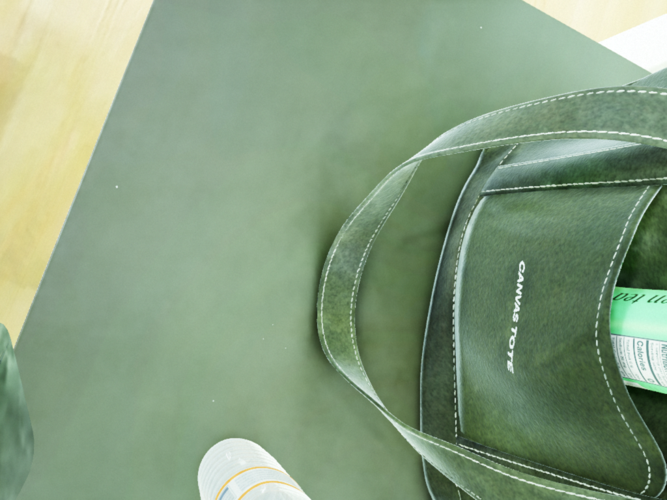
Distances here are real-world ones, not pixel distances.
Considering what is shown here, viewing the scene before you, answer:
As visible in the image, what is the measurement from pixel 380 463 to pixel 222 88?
33.7 centimetres

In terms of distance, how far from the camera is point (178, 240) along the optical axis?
55.4 cm

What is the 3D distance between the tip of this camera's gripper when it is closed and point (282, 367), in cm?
48.9

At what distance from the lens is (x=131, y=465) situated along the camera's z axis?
54.1 cm

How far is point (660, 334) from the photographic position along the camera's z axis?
388 mm

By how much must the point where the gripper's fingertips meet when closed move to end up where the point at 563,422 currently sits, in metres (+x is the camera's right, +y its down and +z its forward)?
(0.148, 0.102, 0.371)

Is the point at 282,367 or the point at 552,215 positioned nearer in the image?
the point at 552,215

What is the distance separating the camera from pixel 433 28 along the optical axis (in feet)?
2.06

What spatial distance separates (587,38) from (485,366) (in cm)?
34.7

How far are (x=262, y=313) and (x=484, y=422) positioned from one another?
197 mm

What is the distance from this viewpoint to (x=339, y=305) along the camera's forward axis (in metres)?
0.59

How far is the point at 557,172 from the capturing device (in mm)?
521

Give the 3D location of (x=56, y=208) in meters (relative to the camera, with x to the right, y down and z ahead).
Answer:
(-0.363, -0.054, 0.941)

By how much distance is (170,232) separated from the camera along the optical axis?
1.813ft

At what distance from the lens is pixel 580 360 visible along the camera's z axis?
1.416ft

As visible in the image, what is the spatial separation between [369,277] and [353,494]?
18.3 cm

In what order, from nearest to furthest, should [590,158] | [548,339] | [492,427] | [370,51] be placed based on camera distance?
[548,339] → [590,158] → [492,427] → [370,51]

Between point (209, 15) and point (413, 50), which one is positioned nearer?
point (209, 15)

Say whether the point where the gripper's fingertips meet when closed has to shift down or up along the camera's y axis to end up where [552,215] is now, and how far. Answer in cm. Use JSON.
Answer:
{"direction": "up", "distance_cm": 3.6}

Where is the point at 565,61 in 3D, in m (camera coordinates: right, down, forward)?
(0.218, -0.177, 0.675)

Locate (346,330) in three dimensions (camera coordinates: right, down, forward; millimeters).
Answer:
(11, 66, 585)

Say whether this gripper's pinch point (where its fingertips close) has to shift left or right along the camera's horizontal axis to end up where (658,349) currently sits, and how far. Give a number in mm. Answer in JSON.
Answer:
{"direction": "right", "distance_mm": 172}

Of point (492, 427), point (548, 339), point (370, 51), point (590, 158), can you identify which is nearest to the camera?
point (548, 339)

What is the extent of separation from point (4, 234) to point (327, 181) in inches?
20.87

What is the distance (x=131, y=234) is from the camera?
0.54 metres

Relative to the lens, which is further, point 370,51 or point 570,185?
point 370,51

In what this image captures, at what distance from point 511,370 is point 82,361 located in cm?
31.2
